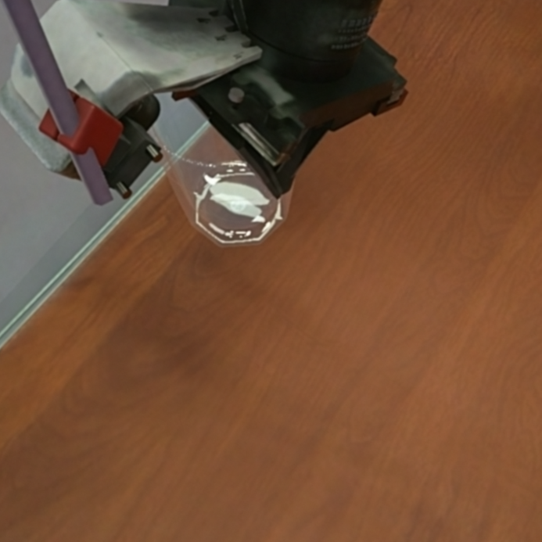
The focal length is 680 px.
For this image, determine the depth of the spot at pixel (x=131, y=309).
Roughly 16.2 inches.
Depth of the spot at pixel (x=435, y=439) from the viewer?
Roughly 14.5 inches.
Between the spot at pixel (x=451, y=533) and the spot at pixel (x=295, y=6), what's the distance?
Roughly 10.4 inches.
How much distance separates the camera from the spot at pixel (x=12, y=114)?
Roughly 9.4 inches.
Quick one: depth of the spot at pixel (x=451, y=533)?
Roughly 13.5 inches.
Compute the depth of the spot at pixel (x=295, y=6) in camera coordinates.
Roughly 9.5 inches.
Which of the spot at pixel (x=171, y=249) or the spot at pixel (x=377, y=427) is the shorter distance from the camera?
The spot at pixel (x=377, y=427).
